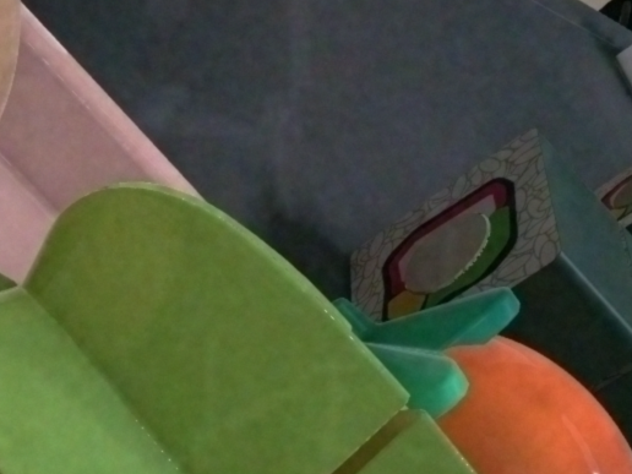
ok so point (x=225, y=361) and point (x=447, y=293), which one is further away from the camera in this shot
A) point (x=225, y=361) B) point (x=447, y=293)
B)
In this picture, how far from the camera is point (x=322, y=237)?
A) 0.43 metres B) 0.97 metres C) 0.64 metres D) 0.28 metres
D)
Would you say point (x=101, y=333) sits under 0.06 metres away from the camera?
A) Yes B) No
B)
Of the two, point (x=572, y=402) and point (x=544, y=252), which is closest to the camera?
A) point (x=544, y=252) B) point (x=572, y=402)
B)
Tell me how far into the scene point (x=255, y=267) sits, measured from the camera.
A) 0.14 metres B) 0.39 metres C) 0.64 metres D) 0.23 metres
A)
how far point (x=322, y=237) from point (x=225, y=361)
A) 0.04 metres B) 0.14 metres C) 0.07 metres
B)
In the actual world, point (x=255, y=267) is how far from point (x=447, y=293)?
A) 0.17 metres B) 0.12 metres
B)
